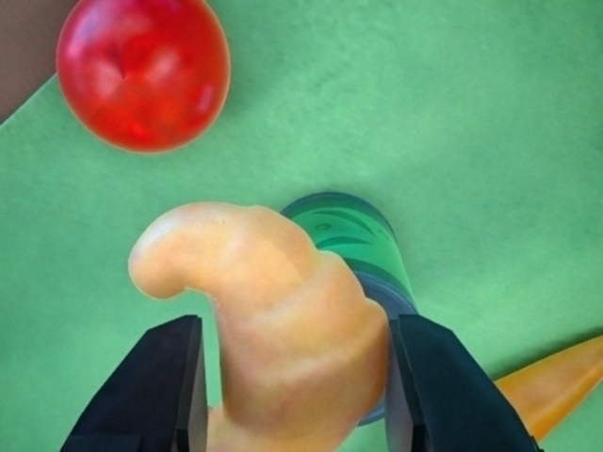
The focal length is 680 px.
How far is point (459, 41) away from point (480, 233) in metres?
0.062

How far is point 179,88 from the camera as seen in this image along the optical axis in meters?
0.163

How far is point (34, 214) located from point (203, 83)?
0.087 meters

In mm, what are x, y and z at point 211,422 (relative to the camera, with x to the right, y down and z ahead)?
(-19, 41, 143)

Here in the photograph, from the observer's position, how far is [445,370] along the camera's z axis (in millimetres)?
112

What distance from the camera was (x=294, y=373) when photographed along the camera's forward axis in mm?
120

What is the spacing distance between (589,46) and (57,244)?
17.7cm

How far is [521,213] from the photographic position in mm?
220

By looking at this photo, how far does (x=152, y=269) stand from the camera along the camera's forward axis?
0.422 feet

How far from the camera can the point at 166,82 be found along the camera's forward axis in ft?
0.528

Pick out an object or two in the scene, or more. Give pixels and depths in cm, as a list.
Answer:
- red round toy fruit (161, 80): 16.0 cm
- curved toy food (298, 377): 12.0 cm

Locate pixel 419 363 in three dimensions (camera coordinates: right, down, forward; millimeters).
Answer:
(20, 23, 113)

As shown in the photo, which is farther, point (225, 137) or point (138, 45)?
point (225, 137)

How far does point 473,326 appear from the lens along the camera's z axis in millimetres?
235

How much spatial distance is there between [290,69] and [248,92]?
0.048 feet

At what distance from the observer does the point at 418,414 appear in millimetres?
102

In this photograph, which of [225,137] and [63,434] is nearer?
[225,137]

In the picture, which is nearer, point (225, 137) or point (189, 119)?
point (189, 119)
